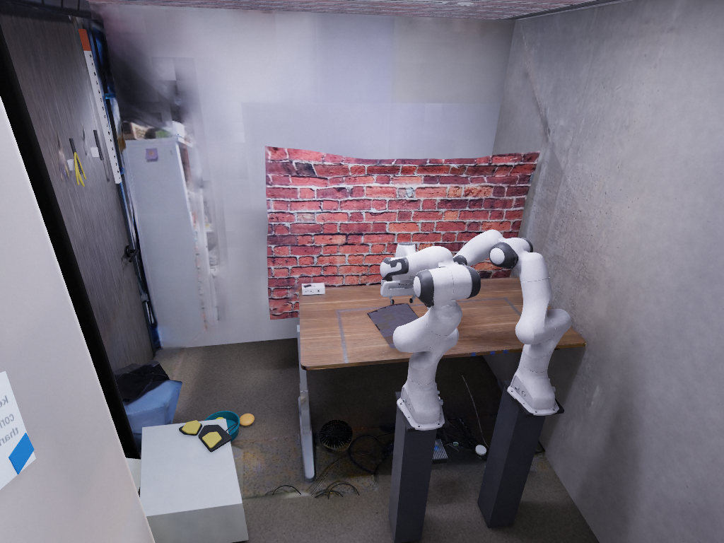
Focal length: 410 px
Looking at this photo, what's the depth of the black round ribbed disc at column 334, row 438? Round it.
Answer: ~8 ft
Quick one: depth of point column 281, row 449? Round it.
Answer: ~8 ft
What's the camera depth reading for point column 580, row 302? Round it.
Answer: ~7 ft
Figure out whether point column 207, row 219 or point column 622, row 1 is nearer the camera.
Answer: point column 622, row 1
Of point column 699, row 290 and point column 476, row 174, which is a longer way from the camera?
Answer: point column 476, row 174
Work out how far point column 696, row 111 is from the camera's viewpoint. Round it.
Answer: ~5 ft
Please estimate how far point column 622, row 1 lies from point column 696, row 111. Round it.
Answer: ~2 ft
